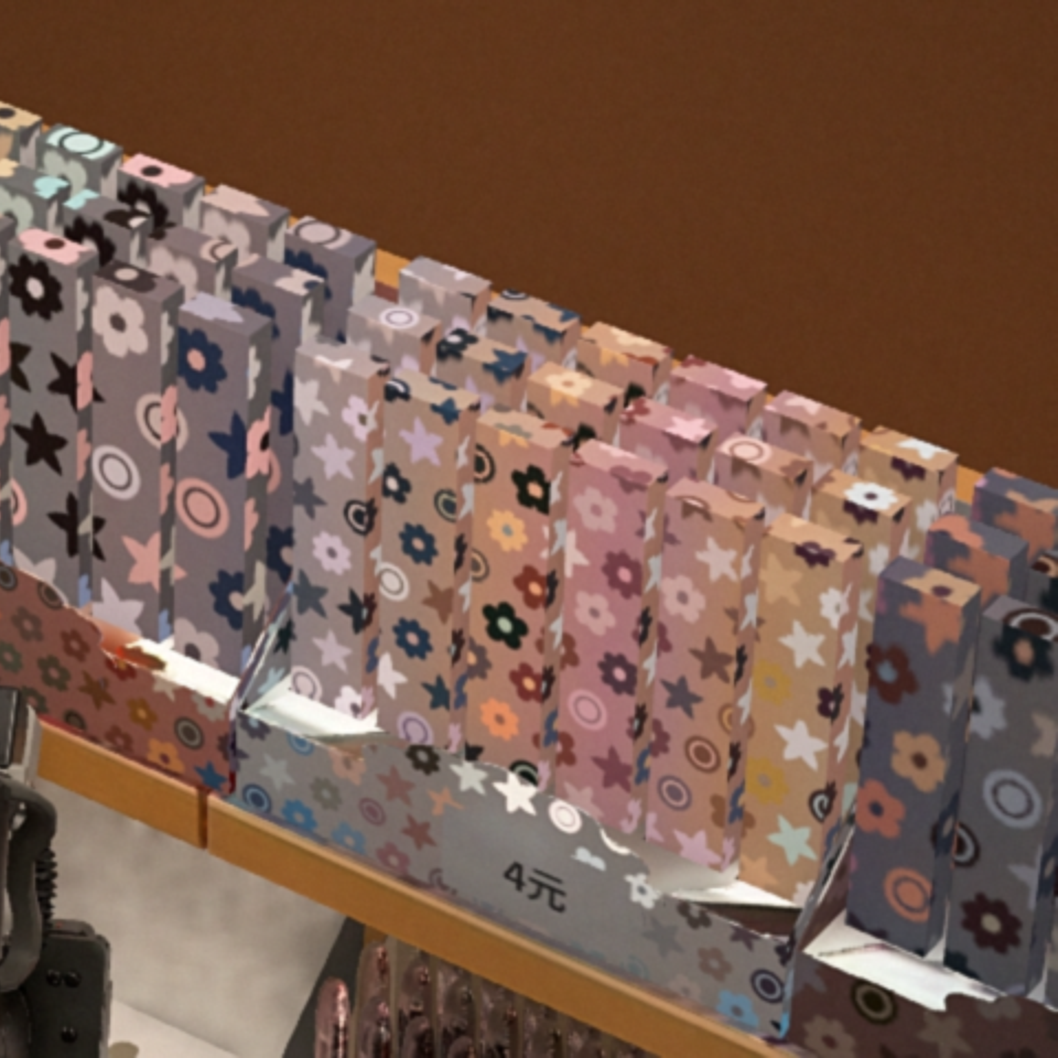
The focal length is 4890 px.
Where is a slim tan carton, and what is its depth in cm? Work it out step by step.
Position in the image: (821, 651)
Endpoints: (749, 706), (850, 714)
Size in the image = √((850 - 749)² + (714 - 706)²) = 101 px
Physical size ≈ 3.2 cm
Depth = focal length · physical size / size in the image = 4890 · 3.2 / 101 = 154.9 cm
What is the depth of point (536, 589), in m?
1.565
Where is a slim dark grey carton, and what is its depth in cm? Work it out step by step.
Position in the image: (221, 591)
Endpoints: (176, 483), (266, 486)
Size in the image = √((266 - 176)² + (486 - 483)²) = 90 px
Physical size ≈ 3.1 cm
Depth = focal length · physical size / size in the image = 4890 · 3.1 / 90 = 168.4 cm
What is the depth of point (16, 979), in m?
1.579
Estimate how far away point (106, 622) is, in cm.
168.4
